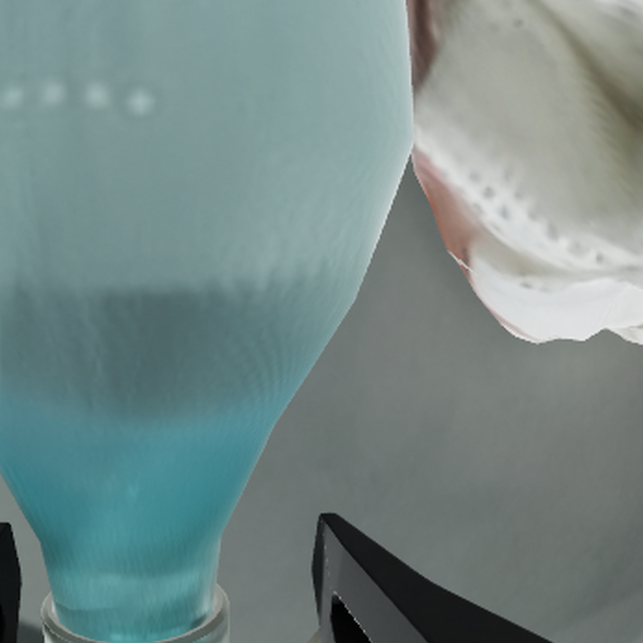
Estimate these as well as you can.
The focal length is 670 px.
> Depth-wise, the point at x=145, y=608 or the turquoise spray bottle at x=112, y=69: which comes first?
The closer one is the turquoise spray bottle at x=112, y=69.
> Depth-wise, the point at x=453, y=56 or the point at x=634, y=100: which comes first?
The closer one is the point at x=634, y=100.
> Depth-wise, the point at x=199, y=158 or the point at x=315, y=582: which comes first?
The closer one is the point at x=199, y=158.
